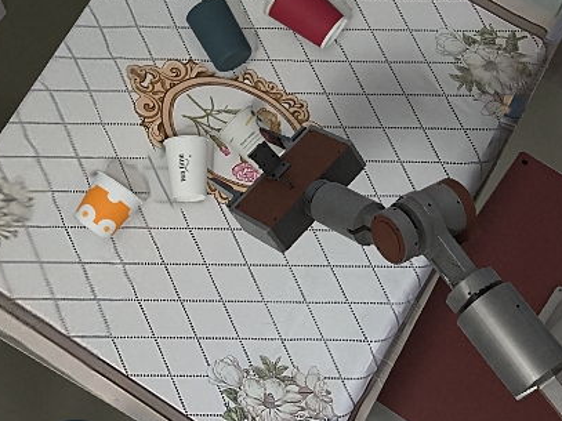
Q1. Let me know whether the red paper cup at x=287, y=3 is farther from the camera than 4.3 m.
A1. No

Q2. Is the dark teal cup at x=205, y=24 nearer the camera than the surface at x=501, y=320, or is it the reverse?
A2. The surface at x=501, y=320

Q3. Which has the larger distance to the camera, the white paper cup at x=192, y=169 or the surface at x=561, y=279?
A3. The surface at x=561, y=279

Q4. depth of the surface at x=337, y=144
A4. About 1.38 m

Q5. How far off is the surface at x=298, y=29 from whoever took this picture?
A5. About 1.83 m

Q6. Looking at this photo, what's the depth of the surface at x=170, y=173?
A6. About 1.76 m

